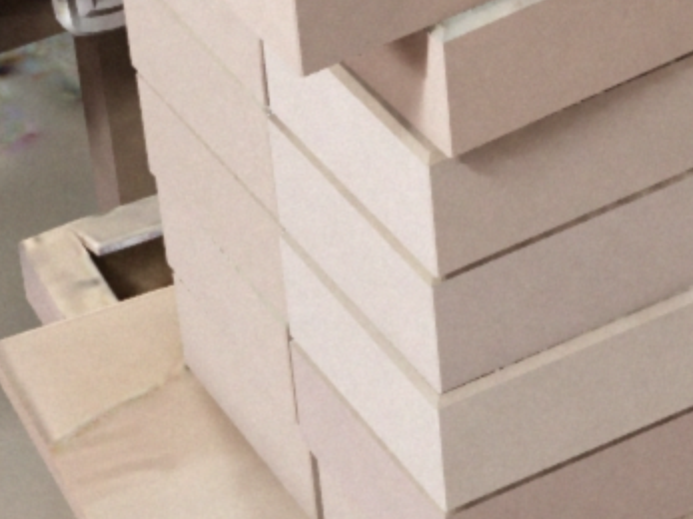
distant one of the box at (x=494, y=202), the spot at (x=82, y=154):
the spot at (x=82, y=154)
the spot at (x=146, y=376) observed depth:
2.03m
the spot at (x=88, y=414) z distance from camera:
2.01m
